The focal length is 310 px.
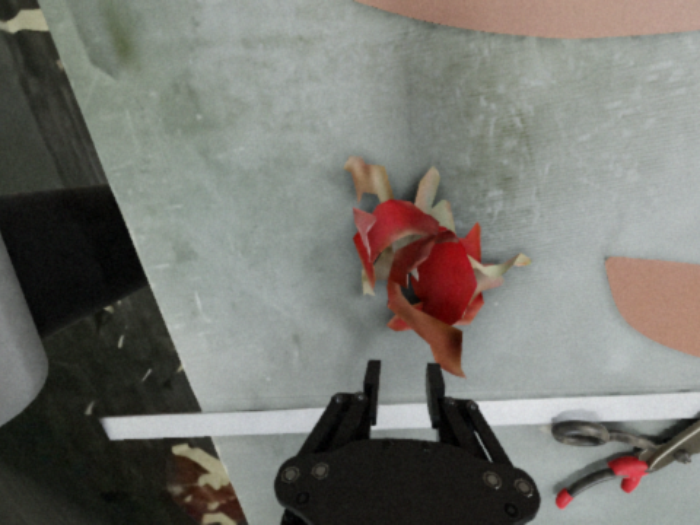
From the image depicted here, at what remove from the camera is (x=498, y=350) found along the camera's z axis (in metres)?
0.233

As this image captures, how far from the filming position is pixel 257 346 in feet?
0.876

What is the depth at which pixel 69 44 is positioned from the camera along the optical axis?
0.213 m

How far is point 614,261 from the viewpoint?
0.193 metres

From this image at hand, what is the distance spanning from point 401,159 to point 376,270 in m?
0.075

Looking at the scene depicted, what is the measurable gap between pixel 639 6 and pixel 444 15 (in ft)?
0.350

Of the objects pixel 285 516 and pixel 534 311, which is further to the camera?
pixel 534 311

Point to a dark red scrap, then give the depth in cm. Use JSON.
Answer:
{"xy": [435, 334], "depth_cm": 19.5}

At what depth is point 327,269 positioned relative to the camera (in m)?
0.234

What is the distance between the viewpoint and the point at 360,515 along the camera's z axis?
0.317 feet

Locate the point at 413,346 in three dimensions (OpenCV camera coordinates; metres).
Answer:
(0.054, 0.067, 0.244)

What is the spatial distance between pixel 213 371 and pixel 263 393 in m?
0.045

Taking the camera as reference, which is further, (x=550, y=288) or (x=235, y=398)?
(x=235, y=398)

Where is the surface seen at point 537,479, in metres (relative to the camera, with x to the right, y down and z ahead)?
(0.179, 0.204, 0.270)

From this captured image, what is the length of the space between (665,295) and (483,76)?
201 mm

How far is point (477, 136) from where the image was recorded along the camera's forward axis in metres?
0.186

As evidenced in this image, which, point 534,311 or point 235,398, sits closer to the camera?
point 534,311

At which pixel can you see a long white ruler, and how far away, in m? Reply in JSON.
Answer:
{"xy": [588, 411], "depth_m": 0.234}

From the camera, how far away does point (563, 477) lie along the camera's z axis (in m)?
0.264
